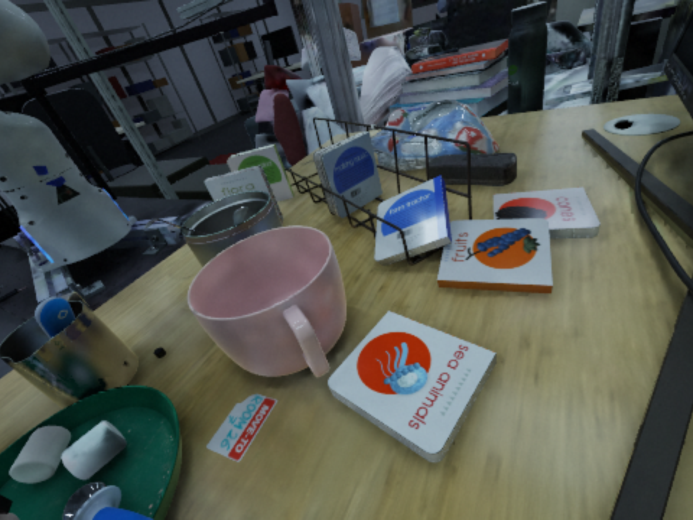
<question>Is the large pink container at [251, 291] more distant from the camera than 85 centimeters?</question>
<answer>Nope</answer>
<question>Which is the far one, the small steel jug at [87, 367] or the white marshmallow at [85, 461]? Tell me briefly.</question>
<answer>The small steel jug, I'd say.</answer>
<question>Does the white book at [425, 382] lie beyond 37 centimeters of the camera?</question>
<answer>Nope</answer>
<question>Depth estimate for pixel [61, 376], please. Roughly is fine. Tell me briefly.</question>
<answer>30 centimeters or so.</answer>
